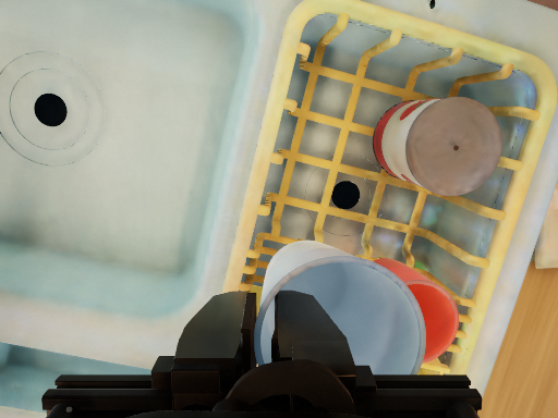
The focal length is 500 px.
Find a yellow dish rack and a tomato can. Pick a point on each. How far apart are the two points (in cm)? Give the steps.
Yellow dish rack: pixel (424, 32), depth ≈ 22.4 cm
Tomato can: pixel (448, 138), depth ≈ 22.6 cm
Offset across the image ≈ 4.9 cm
Depth offset = 22.6 − 22.4 = 0.2 cm
Distance = √(offset across the image² + depth offset²) = √(4.9² + 0.2²) = 4.9 cm
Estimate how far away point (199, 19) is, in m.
0.274
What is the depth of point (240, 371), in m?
0.120
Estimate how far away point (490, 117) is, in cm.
22.6
